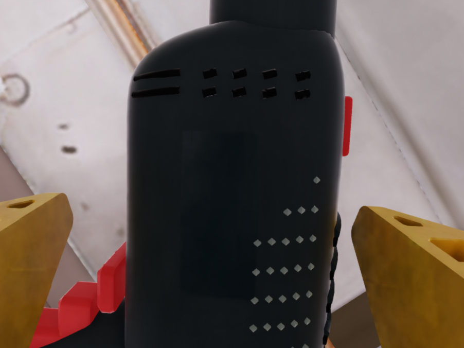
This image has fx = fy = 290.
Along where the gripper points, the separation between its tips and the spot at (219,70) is 1 centimeter.
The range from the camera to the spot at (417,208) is 19 centimeters.
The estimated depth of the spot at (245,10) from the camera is 9 centimeters.
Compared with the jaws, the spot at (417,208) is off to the right.
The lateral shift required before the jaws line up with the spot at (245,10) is 1 centimeter right.
